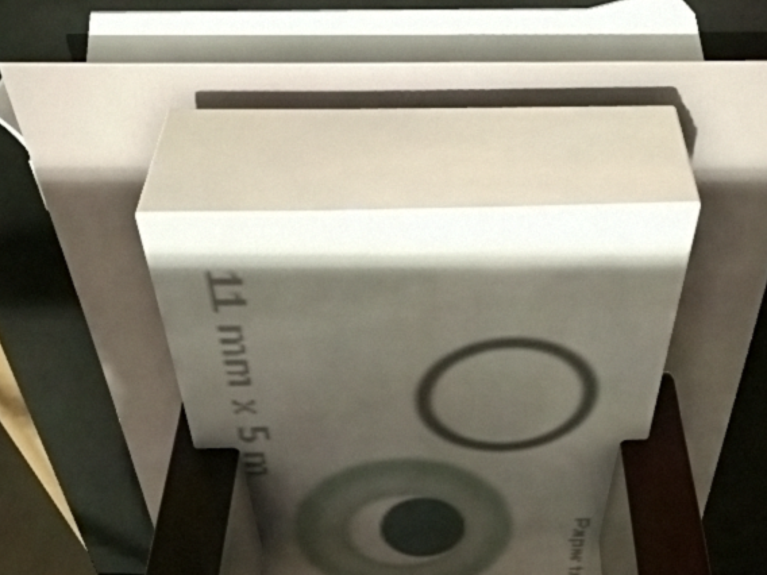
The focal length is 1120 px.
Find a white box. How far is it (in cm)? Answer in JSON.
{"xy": [516, 304], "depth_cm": 10.4}
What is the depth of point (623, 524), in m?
0.117
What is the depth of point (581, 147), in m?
0.102
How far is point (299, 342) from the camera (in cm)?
10.7
